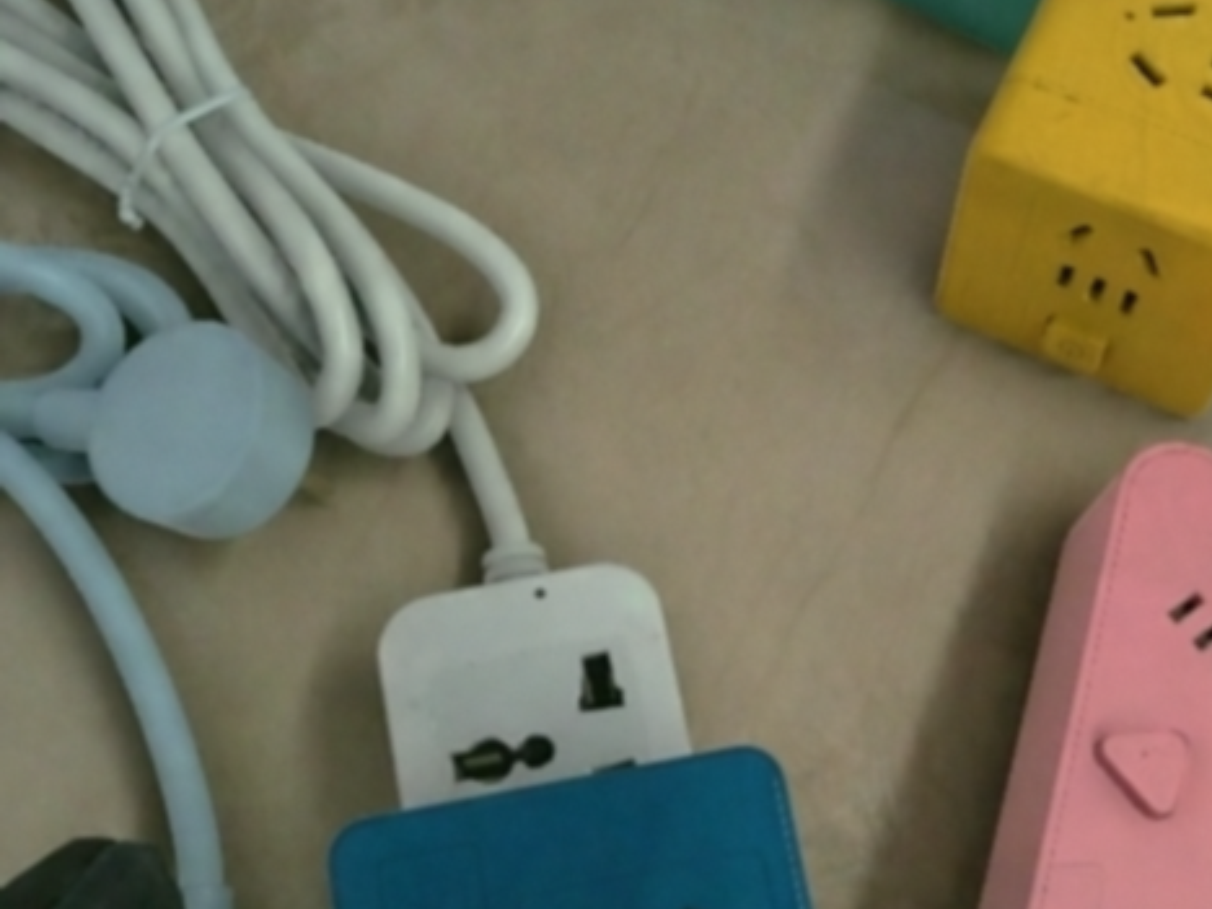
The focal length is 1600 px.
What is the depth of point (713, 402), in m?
0.324
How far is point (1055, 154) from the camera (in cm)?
27.6
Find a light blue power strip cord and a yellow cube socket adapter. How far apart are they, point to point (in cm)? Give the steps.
Light blue power strip cord: pixel (58, 529), depth ~ 28.6 cm
Yellow cube socket adapter: pixel (1197, 99), depth ~ 28.1 cm
Offset in the image plane ~ 21.5 cm
Depth offset = 28.6 - 28.1 = 0.5 cm
Total distance = sqrt(offset in the image plane**2 + depth offset**2) = sqrt(21.5**2 + 0.5**2) = 21.5 cm
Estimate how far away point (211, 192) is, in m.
0.293
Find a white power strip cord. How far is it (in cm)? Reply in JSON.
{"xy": [488, 482], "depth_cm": 30.3}
